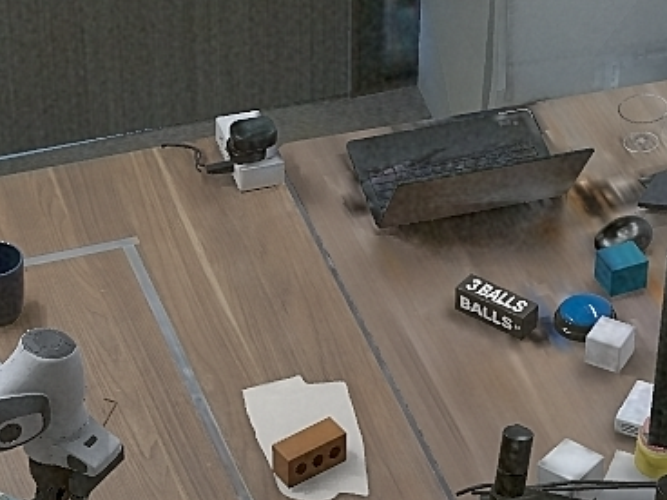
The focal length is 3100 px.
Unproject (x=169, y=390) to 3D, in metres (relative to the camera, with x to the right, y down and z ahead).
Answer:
(-0.235, 0.201, 4.433)

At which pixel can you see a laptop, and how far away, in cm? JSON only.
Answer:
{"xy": [457, 165], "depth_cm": 491.0}

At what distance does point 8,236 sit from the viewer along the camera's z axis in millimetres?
4709

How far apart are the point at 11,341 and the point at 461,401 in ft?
2.169

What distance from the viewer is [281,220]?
4738mm

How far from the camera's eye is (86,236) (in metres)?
4.709

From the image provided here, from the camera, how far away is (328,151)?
16.272 feet

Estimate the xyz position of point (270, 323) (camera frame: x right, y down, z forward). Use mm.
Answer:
(-92, 108, 4548)

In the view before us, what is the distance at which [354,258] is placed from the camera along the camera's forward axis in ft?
15.580

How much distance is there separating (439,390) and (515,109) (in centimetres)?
68.9

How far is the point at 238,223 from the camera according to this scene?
15.524 ft

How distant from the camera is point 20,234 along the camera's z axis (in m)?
4.713

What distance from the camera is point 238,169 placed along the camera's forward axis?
4.774 m

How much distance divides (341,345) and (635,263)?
477mm
